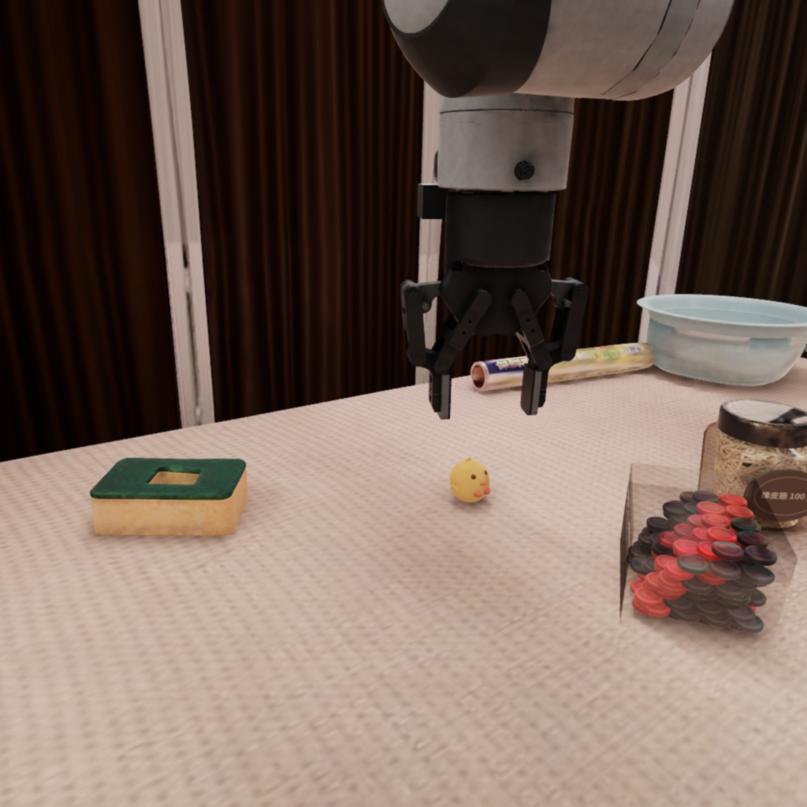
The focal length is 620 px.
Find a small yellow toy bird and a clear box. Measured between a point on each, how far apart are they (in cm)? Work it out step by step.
Small yellow toy bird: at (470, 481), depth: about 51.8 cm
Clear box: at (677, 611), depth: about 36.8 cm
Difference across the image: about 12.2 cm
Depth difference = 51.8 - 36.8 = 15.0 cm
Straight-line distance = sqrt(difference across the image^2 + depth difference^2) = sqrt(12.2^2 + 15.0^2) = 19.3 cm
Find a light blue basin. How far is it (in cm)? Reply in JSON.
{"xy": [775, 341], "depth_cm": 82.9}
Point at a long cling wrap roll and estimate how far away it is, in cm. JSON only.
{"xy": [605, 355], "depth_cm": 89.2}
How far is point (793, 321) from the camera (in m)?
0.937
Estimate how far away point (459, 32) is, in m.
0.260
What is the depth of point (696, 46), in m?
0.308
